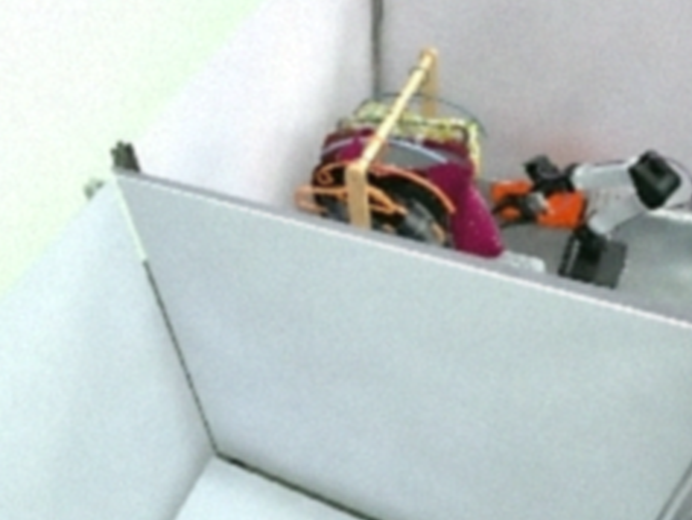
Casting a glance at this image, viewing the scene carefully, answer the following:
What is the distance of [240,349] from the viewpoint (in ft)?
4.780

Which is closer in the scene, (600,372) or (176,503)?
(600,372)

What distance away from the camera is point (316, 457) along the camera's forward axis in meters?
1.678

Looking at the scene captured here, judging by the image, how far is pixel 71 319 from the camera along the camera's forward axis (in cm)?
118.8

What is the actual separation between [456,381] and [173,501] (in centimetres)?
90.8

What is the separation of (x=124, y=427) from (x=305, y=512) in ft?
1.762

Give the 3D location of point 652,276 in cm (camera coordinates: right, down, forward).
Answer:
(86.4, 5.7, 219.7)

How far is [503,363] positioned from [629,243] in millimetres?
1308

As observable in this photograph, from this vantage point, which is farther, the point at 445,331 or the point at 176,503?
the point at 176,503

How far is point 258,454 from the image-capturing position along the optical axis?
5.964ft

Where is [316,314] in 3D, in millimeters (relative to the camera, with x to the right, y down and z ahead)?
(-57, 99, 1253)

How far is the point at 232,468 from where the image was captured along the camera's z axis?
5.953ft

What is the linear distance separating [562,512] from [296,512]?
0.643 metres

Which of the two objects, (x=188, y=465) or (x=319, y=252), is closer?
(x=319, y=252)

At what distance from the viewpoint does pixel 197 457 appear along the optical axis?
1813 millimetres

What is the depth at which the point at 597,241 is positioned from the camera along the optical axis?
86.02 inches

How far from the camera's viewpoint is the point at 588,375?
3.548 ft
